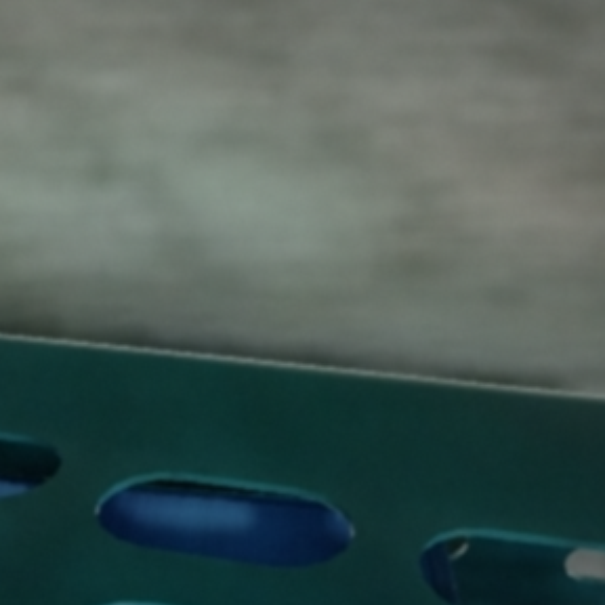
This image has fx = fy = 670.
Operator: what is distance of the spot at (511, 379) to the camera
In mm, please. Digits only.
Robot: 105
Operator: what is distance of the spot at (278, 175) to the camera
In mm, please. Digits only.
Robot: 88
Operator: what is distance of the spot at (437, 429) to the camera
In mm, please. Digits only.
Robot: 79
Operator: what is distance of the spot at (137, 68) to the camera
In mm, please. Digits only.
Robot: 81
